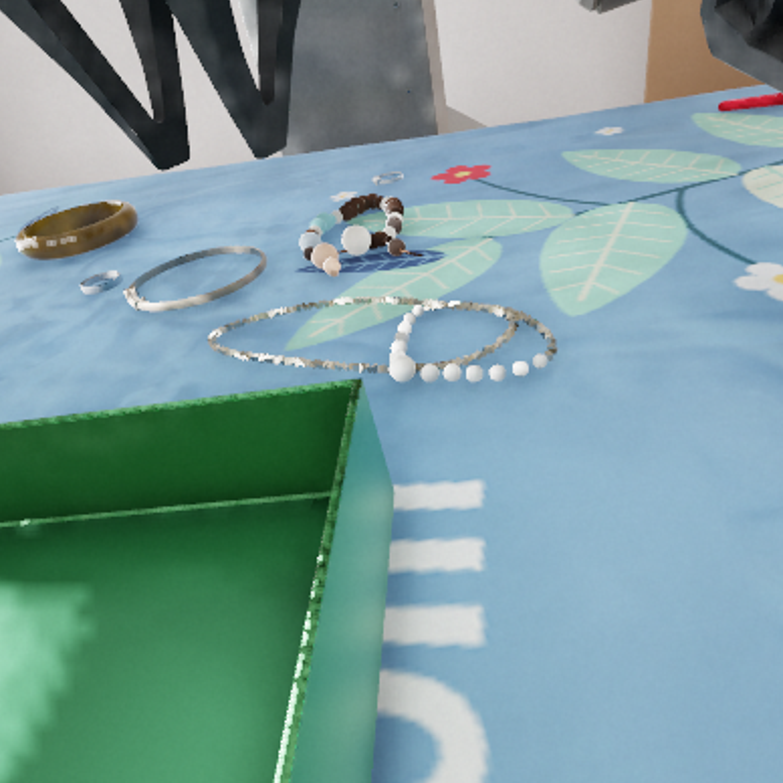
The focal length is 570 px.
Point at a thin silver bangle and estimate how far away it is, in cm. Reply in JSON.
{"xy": [146, 277], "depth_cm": 29.2}
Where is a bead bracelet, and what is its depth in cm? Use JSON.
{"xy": [394, 208], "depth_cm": 29.9}
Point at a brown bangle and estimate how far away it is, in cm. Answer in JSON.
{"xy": [109, 229], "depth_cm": 35.0}
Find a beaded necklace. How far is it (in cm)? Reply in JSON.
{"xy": [398, 362], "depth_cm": 17.2}
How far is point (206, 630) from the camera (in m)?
0.114
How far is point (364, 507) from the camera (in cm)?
10.7
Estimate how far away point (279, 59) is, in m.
0.180
